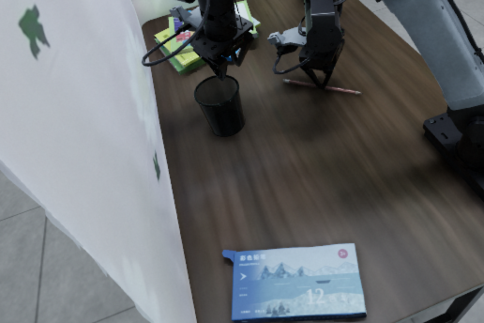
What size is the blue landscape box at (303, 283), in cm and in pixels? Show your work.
Physical size ≈ 18.1 cm
Endpoints: (232, 287), (361, 280)
Apparent size = √((361 − 232)² + (287 − 280)²) = 129 px
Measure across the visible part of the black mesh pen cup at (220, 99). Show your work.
Physical size ≈ 12.4 cm
Endpoints: (209, 76), (237, 132)
Apparent size = √((237 − 209)² + (132 − 76)²) = 63 px
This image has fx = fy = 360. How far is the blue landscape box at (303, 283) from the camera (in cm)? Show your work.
Distance from the camera = focal length × physical size ÷ apparent size = 360 × 18.1 ÷ 129 = 50.5 cm
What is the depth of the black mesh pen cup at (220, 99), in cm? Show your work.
Distance from the camera = focal length × physical size ÷ apparent size = 360 × 12.4 ÷ 63 = 70.9 cm
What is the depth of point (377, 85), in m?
0.777
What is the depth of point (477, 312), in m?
1.112
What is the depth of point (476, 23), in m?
2.049
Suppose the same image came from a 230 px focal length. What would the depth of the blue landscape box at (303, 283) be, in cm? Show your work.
Distance from the camera = focal length × physical size ÷ apparent size = 230 × 18.1 ÷ 129 = 32.3 cm
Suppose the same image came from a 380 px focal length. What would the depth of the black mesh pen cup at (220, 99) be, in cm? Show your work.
Distance from the camera = focal length × physical size ÷ apparent size = 380 × 12.4 ÷ 63 = 74.8 cm
